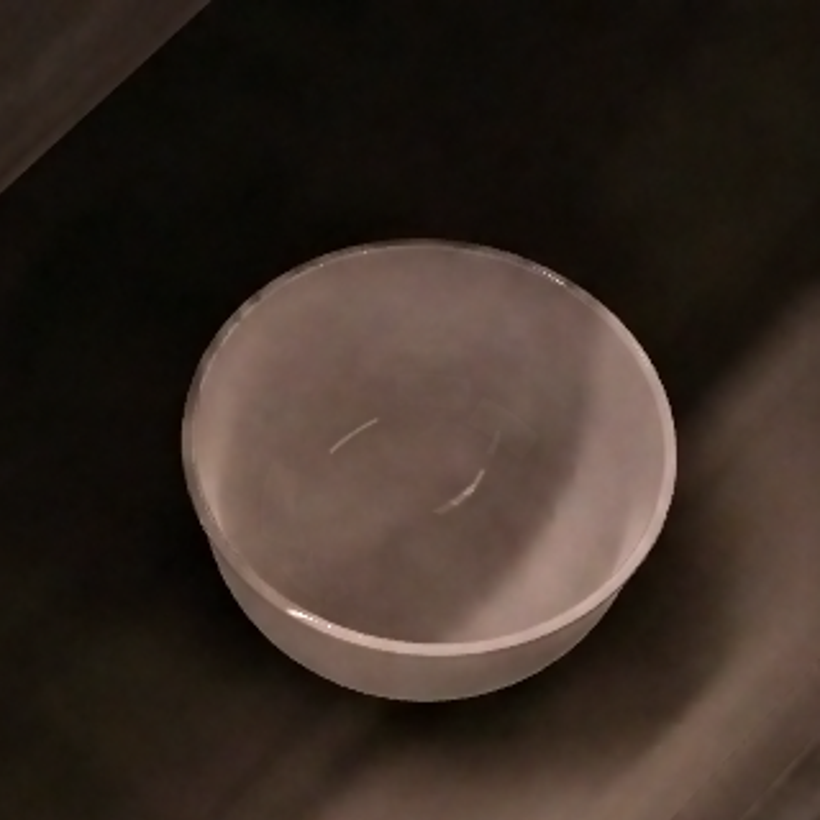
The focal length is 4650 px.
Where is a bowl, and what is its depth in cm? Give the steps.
Pixel: (459, 434)
Edge pixels: (256, 627), (589, 294)
Span in pixels = √((589 - 256)² + (627 - 294)²) = 471 px
Actual span ≈ 12.8 cm
Depth = focal length · actual span / span in pixels = 4650 · 12.8 / 471 = 126.4 cm
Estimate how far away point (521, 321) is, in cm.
124.1
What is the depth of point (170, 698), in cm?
124.3
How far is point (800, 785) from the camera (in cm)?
111.5
